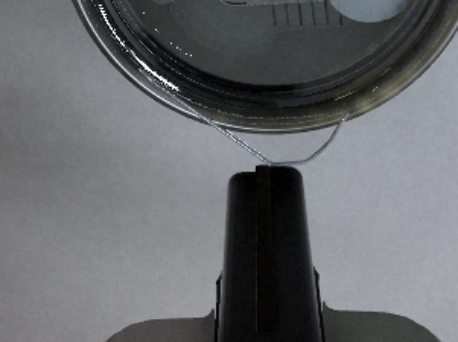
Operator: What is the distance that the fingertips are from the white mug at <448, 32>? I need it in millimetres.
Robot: 75
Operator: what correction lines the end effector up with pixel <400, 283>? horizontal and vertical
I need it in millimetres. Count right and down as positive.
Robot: [58, 137]
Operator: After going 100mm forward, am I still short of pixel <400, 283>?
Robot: yes
